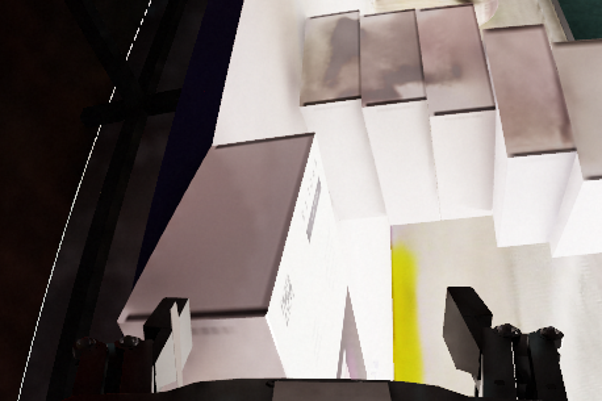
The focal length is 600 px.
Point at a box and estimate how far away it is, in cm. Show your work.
Position in the image: (476, 116)
Edges: (428, 115), (495, 106)
Span in the image = sqrt((495 - 428)**2 + (115 - 106)**2) = 68 px
Actual span ~ 4.9 cm
Distance = focal length * actual span / span in the image = 600 * 4.9 / 68 = 43.2 cm
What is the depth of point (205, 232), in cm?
21.2
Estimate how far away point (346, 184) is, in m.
0.545
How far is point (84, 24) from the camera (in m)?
1.207
